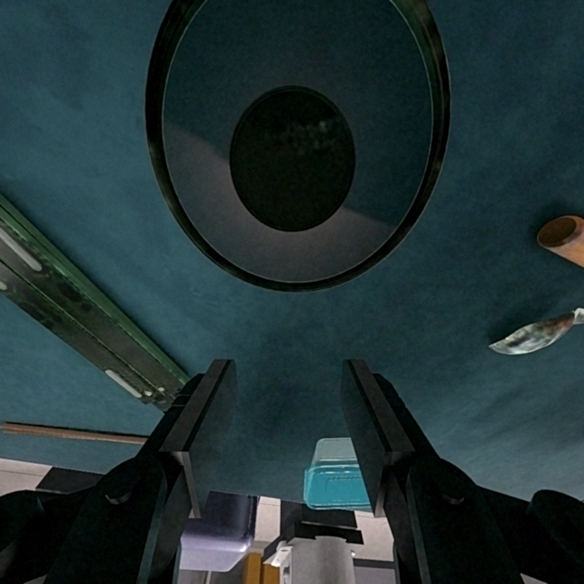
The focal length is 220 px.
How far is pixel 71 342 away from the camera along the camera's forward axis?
0.20 metres

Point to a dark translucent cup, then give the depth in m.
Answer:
(339, 94), 0.114 m

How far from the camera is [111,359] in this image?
209 millimetres

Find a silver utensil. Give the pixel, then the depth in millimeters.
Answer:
[547,327], 177 millimeters

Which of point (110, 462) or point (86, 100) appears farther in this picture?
point (110, 462)

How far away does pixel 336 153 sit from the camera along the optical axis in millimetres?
143

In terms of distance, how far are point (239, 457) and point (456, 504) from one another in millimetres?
382

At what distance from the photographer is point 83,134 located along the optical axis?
13.7 cm

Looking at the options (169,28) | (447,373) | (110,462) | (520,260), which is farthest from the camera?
(110,462)

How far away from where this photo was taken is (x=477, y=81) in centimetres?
12.8

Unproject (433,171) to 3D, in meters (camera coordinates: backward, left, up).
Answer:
(-0.067, -0.044, 0.037)

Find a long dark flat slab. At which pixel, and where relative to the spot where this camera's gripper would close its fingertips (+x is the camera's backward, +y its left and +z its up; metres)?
(39, 293), offset (-0.093, 0.200, 0.034)

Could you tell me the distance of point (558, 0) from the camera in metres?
0.11

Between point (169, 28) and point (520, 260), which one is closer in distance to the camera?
point (169, 28)

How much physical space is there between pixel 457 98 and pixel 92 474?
2.360 feet

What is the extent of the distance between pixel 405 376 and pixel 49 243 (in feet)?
1.17

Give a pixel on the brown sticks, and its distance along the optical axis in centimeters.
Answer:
(9, 426), 27.4 centimeters

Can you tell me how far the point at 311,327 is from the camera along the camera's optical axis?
214 millimetres

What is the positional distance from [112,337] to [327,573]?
613 millimetres

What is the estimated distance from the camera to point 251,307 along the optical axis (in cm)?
20.1

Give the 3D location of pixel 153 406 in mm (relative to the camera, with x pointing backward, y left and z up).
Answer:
(-268, 171, -141)
